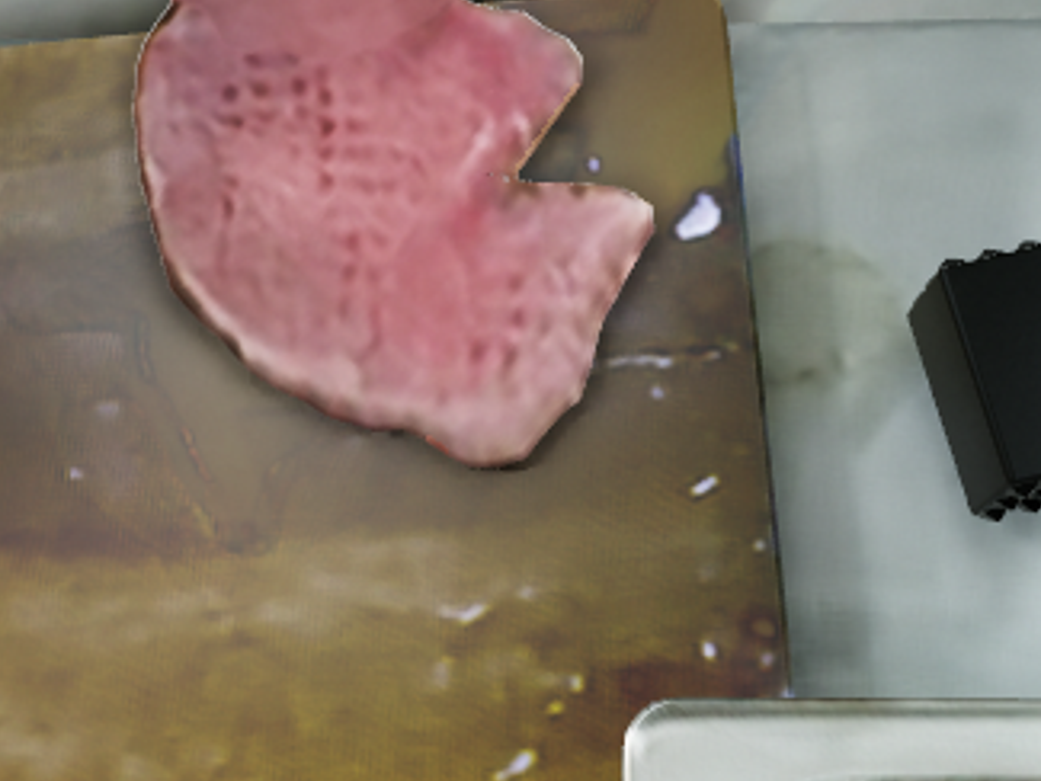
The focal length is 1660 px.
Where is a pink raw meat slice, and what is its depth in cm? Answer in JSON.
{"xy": [379, 78], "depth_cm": 46.0}
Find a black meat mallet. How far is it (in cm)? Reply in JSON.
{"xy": [975, 356], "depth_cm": 41.4}
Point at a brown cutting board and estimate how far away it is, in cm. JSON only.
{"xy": [229, 539], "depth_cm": 44.3}
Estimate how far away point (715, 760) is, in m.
0.343
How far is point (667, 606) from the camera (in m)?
0.427
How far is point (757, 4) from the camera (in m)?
0.483
